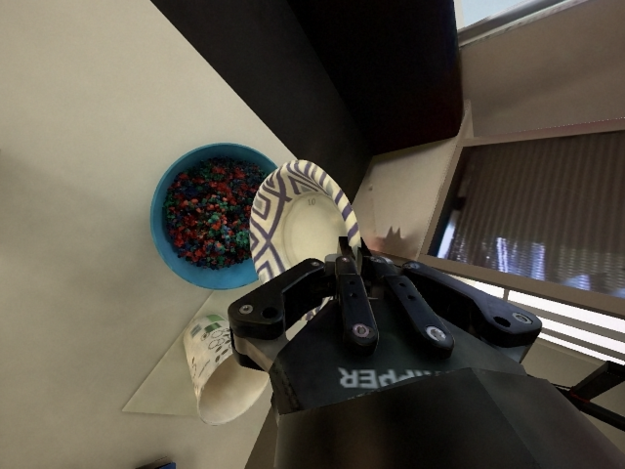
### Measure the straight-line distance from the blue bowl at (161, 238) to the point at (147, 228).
0.055 m

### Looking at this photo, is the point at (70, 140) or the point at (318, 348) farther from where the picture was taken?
The point at (70, 140)

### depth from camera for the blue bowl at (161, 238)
0.212 m

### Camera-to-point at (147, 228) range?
0.246 m

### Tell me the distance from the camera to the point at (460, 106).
0.740 m

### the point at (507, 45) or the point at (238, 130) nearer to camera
The point at (238, 130)

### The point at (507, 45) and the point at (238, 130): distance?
0.887 m

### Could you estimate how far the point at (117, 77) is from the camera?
0.210 m

